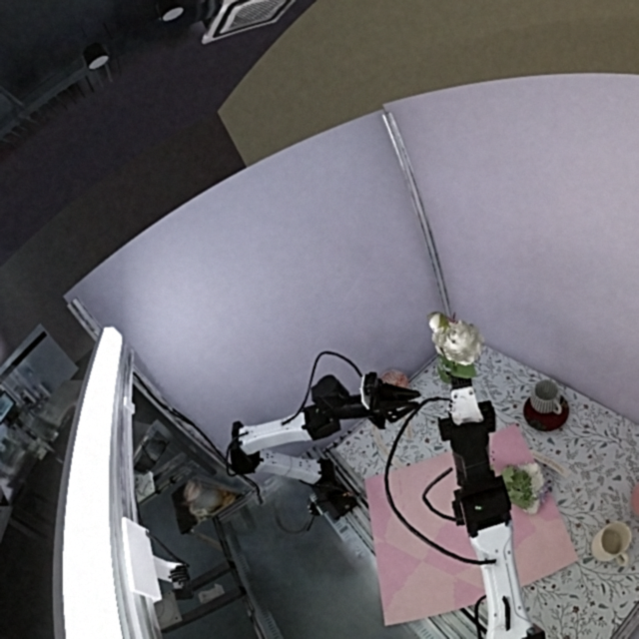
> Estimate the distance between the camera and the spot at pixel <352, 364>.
26.6 in.
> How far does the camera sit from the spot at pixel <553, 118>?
18.5 in.
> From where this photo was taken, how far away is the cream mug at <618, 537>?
17.7 in.
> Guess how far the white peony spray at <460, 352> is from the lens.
17.6 in.
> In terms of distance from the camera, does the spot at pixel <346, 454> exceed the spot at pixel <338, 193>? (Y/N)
Y.
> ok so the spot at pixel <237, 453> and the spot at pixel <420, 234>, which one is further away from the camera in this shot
The spot at pixel <420, 234>.
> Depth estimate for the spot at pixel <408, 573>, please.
26.6 in.
